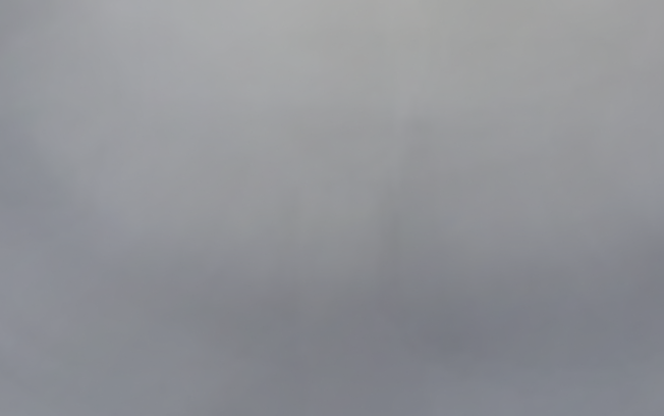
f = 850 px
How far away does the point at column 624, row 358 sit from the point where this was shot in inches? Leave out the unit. 0.9
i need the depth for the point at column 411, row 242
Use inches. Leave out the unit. 0.9
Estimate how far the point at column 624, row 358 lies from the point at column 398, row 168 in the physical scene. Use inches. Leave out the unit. 0.3
